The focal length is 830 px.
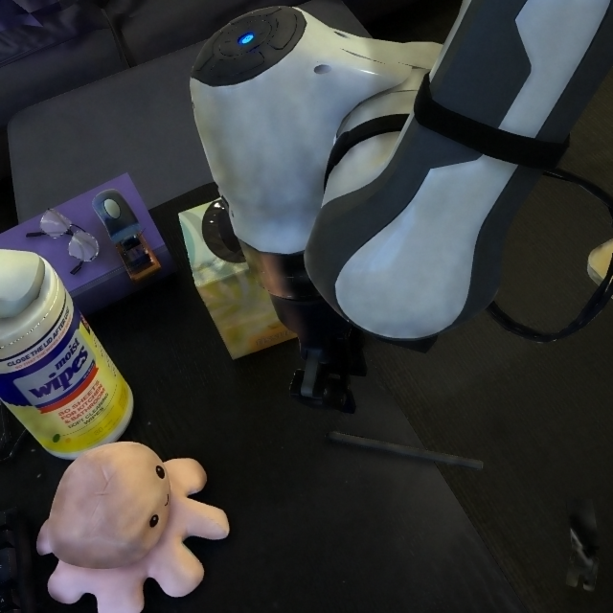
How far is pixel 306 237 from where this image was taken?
51.8 centimetres

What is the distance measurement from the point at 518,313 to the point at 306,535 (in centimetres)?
109.4

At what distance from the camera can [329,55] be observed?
445 mm

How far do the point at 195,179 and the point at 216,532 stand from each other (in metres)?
0.909

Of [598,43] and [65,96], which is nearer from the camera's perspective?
[598,43]

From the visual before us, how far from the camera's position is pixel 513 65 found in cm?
32.4

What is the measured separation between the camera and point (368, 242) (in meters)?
0.396

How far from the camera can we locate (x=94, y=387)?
2.638ft

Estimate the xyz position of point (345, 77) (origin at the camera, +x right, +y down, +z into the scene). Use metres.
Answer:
(0.021, -0.124, 0.448)

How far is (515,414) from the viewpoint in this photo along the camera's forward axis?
1599 millimetres

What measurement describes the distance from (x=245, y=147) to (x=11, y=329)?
0.343 metres

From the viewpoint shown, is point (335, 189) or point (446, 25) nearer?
point (335, 189)

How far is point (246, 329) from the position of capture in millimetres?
867

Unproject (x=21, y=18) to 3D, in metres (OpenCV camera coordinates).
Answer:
(-0.673, -0.680, 1.961)

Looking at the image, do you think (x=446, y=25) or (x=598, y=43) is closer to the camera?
(x=598, y=43)

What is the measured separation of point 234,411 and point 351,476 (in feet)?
0.486

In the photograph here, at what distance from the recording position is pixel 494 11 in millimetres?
313
